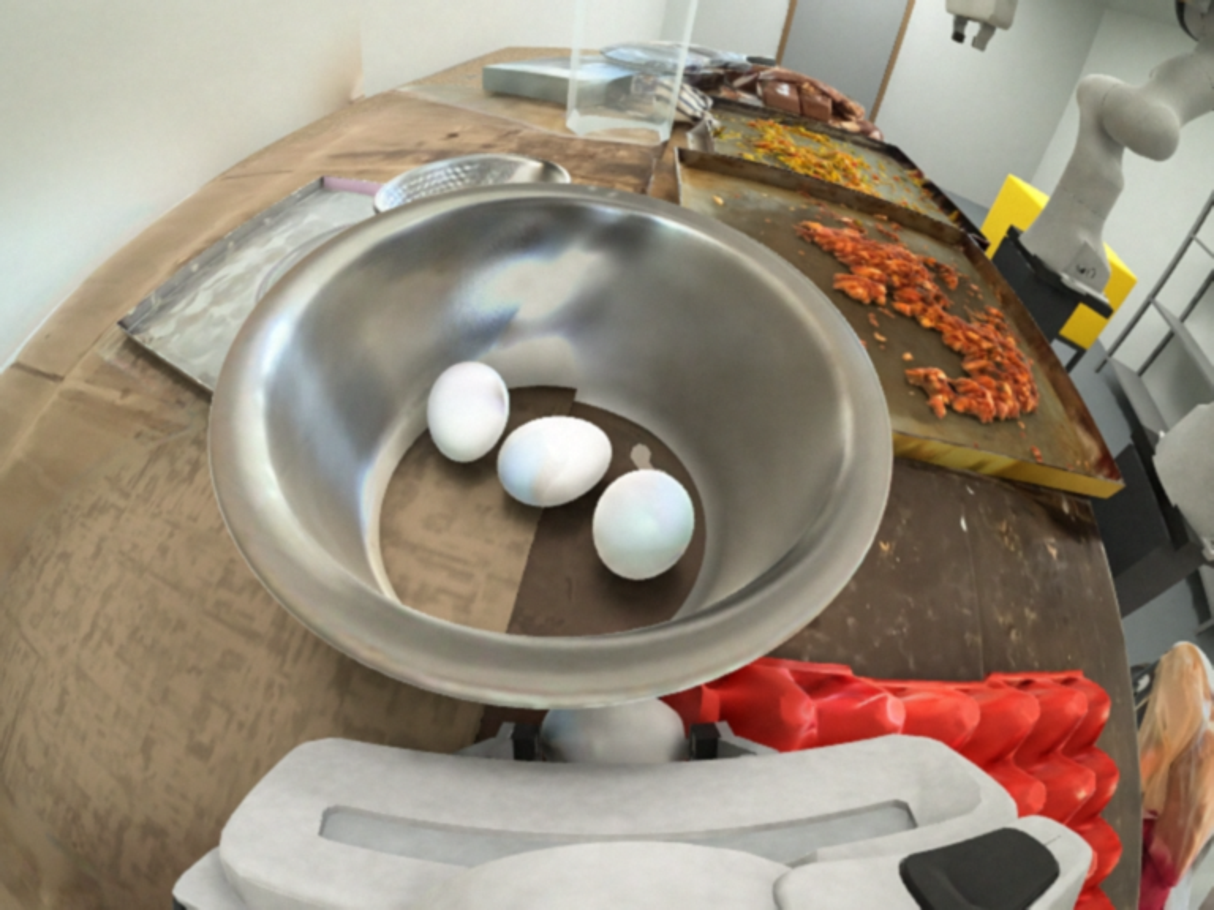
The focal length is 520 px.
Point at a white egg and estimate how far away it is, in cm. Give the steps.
Location: (470, 416)
Opposite edges: (426, 411), (508, 411)
Size in pixels = 508 - 426 = 82 px
Physical size ~ 4.4 cm
Depth = focal length * physical size / size in pixels = 520 * 4.4 / 82 = 27.9 cm
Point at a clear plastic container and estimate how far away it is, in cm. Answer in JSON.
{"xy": [622, 65], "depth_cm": 53.7}
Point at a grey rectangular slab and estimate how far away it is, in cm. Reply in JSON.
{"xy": [550, 81], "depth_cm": 73.5}
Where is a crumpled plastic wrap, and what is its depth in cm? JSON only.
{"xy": [705, 56], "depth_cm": 92.9}
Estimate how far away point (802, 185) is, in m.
0.587
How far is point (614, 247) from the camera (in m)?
0.261
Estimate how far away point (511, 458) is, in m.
0.245
